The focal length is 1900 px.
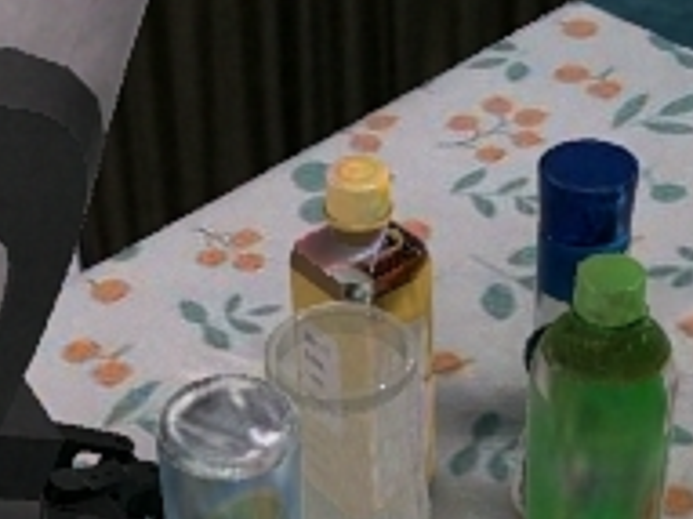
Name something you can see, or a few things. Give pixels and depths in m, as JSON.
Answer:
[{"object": "green bottle", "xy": [585, 502], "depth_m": 0.855}]

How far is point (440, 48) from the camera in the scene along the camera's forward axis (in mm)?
1796

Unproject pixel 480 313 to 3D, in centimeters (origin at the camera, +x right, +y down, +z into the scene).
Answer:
(7.9, 3.2, 114.1)

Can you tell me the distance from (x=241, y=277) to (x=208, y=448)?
0.48 metres

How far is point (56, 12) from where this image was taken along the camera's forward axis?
0.38 metres

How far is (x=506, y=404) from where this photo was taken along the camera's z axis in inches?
42.28

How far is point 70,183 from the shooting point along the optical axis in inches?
15.25

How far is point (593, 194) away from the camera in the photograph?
0.95 metres

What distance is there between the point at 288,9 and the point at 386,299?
33.53 inches

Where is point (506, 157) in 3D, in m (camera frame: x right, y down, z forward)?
(0.104, -0.067, 1.276)

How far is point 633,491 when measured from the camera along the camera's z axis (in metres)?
0.85

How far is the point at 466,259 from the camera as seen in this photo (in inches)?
46.69

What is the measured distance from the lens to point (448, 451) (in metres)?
1.04
